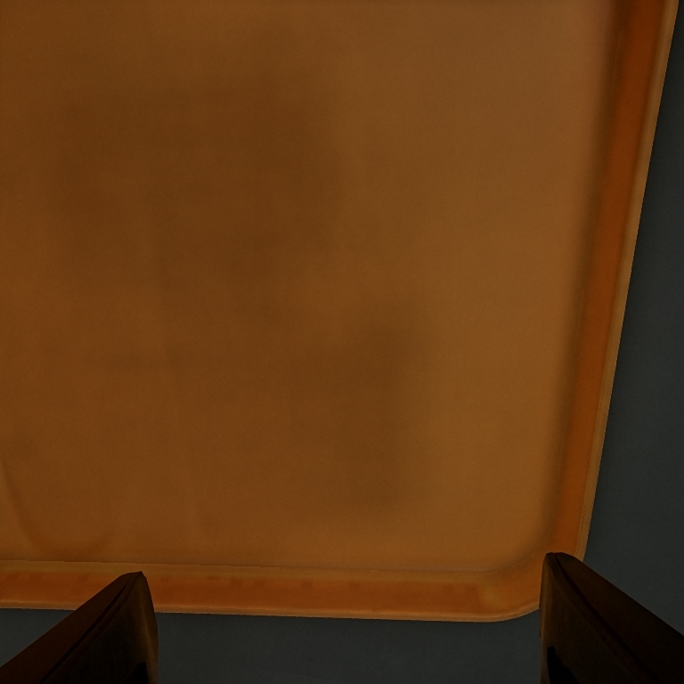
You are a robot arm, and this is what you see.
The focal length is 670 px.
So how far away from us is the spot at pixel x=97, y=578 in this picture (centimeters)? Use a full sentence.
The z-distance from the camera to the spot at pixel x=97, y=578 is 22.9 cm.
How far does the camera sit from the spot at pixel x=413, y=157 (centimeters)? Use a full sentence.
The range from the camera to the spot at pixel x=413, y=157 is 17.9 cm.
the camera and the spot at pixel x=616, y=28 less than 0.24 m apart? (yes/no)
Yes.
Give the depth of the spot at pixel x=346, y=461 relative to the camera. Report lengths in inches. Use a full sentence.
From the lens, the spot at pixel x=346, y=461 is about 8.5 in away.
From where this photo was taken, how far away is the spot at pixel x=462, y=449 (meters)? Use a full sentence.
Seen from the camera, the spot at pixel x=462, y=449 lies at a depth of 0.212 m.
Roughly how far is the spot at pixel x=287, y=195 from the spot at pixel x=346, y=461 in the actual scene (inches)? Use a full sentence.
The 3D distance between the spot at pixel x=287, y=195 and the spot at pixel x=346, y=461 comes to 3.4 in.
